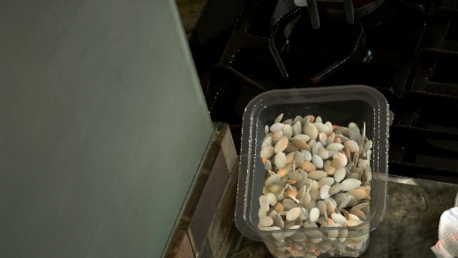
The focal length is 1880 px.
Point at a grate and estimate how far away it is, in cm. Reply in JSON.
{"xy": [279, 48], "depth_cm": 217.5}
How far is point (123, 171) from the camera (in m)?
1.585
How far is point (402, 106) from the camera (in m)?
2.098
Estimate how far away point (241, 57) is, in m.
2.223
